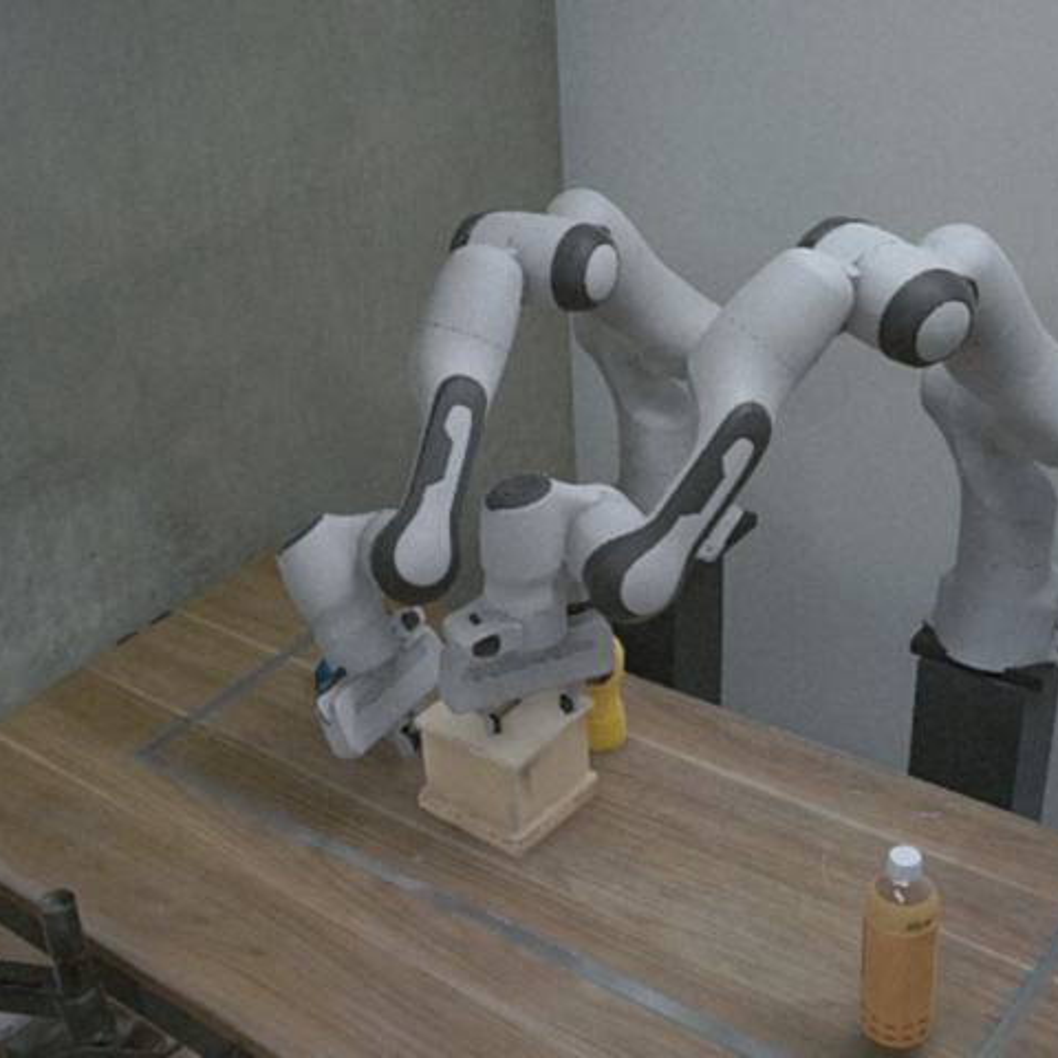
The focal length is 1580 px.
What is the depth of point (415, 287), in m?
2.553
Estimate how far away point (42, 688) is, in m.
2.141
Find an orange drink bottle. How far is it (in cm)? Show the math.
Pixel: (911, 968)
Edge pixels: (862, 957), (936, 960)
Size in pixels = sqrt((936 - 862)**2 + (960 - 957)**2) = 74 px
True size ~ 6.5 cm
Distance = focal length * true size / size in pixels = 1580 * 6.5 / 74 = 138.8 cm
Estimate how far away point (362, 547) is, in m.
1.793
